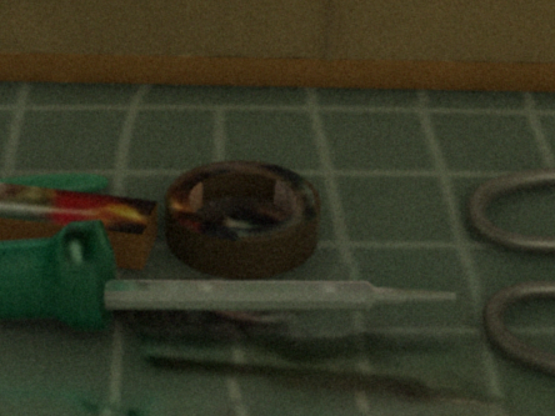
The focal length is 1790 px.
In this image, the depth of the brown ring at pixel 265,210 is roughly 678 mm.
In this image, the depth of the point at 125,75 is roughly 770 mm.
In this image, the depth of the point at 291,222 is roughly 650 mm.
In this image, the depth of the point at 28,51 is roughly 764 mm.
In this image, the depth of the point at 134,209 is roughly 656 mm.
